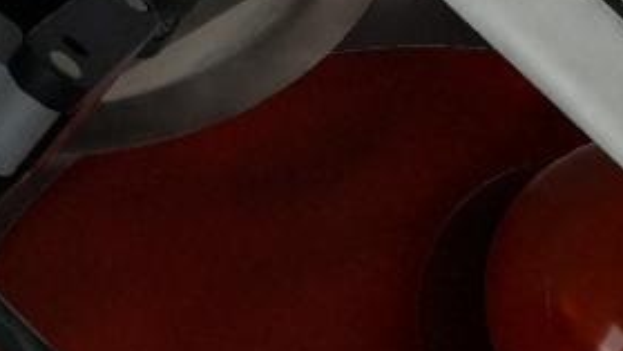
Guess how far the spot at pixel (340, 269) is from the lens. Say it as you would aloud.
seven hundred forty-four millimetres

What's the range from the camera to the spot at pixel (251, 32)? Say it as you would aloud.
seven hundred two millimetres

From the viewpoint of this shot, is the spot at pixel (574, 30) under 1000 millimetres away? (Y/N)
Y

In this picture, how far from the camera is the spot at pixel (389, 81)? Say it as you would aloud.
seven hundred sixty millimetres

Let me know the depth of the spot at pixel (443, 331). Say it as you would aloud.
seven hundred twenty-seven millimetres

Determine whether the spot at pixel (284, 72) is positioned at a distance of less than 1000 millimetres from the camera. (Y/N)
Y

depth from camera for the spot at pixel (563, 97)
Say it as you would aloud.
four hundred forty-nine millimetres

